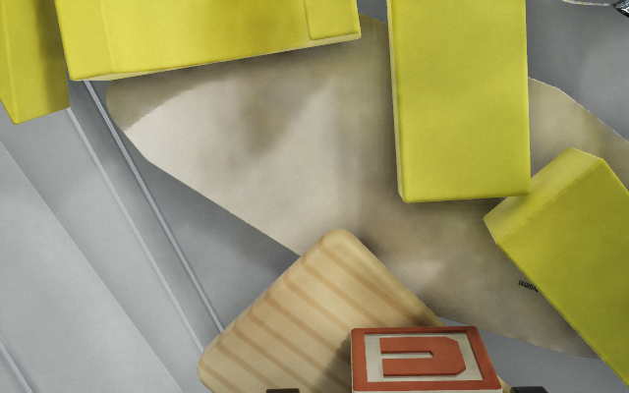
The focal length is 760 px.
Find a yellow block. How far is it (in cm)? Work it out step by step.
Location: (443, 64)
Edges: (393, 101), (527, 97)
Span in pixels = sqrt((527 - 393)**2 + (101 - 97)**2) = 134 px
Physical span ~ 2.8 cm
Depth = focal length * physical span / span in pixels = 760 * 2.8 / 134 = 15.9 cm
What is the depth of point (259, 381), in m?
0.18
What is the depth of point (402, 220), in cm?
18.2
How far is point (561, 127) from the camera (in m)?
0.17
